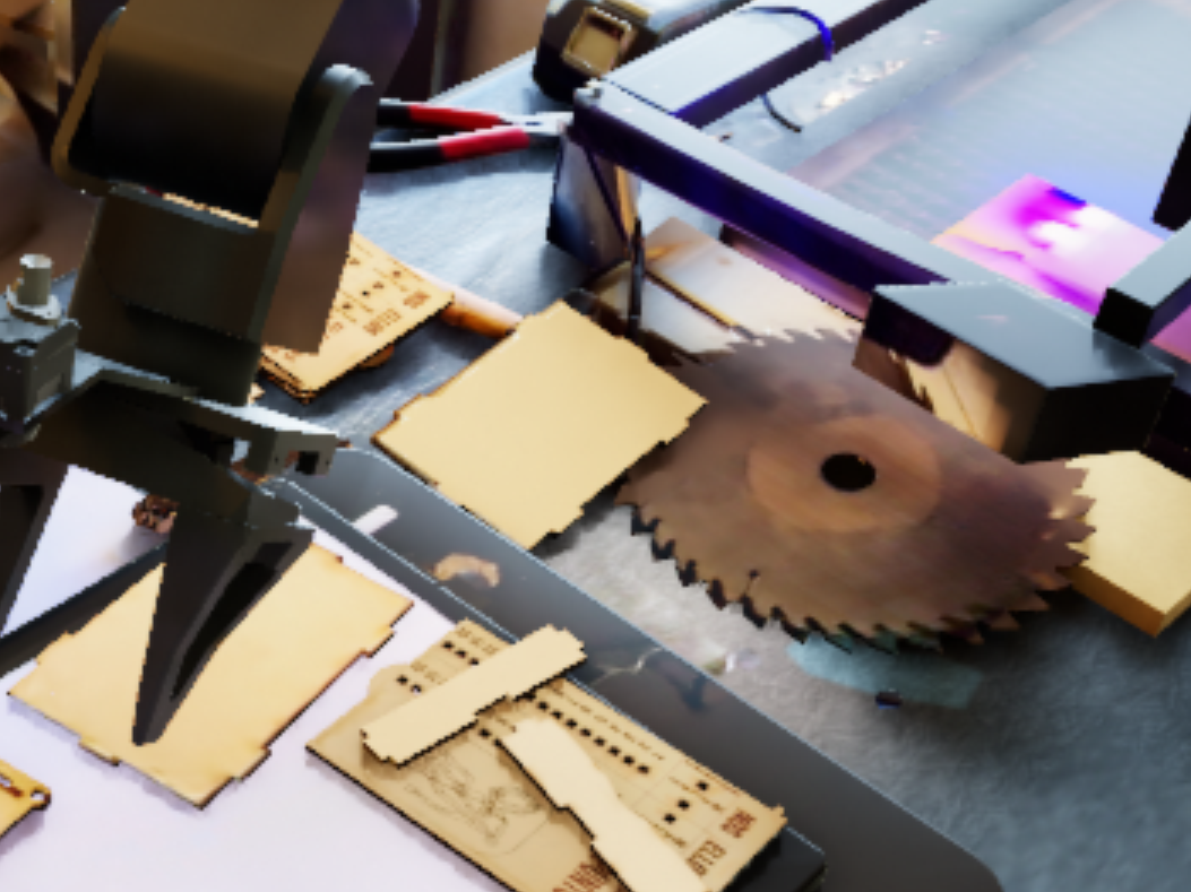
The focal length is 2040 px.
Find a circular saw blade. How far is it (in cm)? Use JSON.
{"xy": [721, 507], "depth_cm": 81.3}
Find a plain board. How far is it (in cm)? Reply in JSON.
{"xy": [602, 395], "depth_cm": 84.2}
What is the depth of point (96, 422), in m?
0.558
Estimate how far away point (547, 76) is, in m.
1.049
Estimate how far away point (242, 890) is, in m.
0.615
